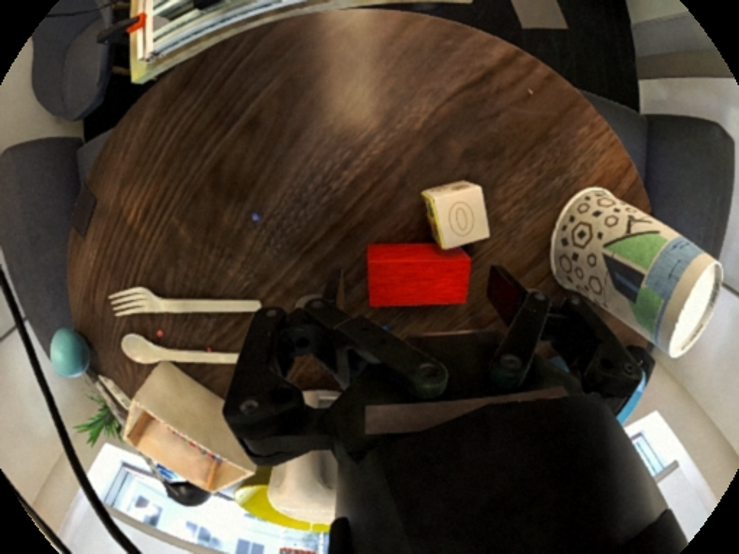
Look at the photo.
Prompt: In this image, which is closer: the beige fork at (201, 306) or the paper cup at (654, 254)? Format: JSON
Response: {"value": "paper cup"}

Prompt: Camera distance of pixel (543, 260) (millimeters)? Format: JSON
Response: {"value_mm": 191}

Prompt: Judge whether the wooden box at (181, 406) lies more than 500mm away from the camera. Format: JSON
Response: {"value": false}

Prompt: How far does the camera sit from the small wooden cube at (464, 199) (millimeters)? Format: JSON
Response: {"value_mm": 142}

